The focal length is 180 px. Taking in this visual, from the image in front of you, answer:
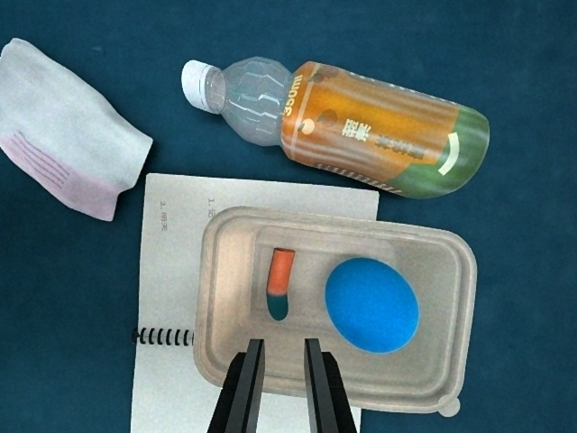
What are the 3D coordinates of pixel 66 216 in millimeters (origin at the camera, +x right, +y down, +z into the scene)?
(-214, 0, 171)

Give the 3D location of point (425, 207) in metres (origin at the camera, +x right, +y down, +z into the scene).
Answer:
(0.132, -0.009, 0.170)

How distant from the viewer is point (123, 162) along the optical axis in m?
0.156

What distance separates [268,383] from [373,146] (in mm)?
172

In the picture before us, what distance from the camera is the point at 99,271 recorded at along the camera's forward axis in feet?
0.564

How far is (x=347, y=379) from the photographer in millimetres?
129

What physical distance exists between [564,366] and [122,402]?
0.433 meters

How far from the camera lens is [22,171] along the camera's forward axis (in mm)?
170

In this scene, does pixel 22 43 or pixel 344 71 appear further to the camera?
pixel 22 43

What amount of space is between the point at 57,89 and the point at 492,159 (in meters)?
0.390

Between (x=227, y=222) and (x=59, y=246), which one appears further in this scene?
(x=59, y=246)

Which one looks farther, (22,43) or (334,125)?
(22,43)

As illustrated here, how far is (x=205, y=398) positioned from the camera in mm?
165

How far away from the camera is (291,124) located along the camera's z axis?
0.368 ft

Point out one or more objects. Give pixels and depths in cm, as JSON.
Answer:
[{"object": "blue ball", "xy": [390, 307], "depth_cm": 10.6}, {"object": "clear bottle", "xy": [353, 127], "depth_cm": 10.9}, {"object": "orange bent stick", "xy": [279, 282], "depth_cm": 14.5}]

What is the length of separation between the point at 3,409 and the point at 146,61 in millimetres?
366

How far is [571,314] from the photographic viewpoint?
6.75 inches

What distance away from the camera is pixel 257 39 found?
0.168 meters
